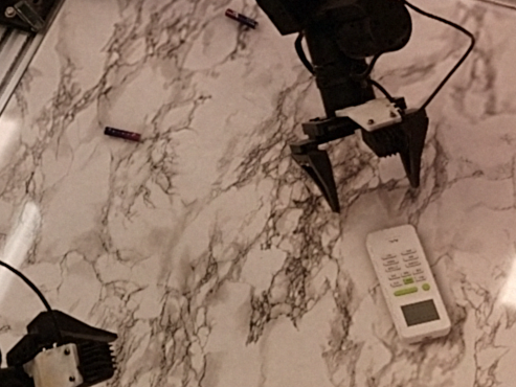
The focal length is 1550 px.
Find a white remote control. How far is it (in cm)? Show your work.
Position in the image: (395, 247)
Edges: (383, 292), (432, 275)
Span in pixels = √((432 - 383)² + (292 - 275)²) = 52 px
Actual span ≈ 5.7 cm
Distance from the camera = focal length · actual span / span in pixels = 1550 · 5.7 / 52 = 169.9 cm
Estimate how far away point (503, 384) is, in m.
1.618
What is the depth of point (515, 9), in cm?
194.7
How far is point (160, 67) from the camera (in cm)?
186.4
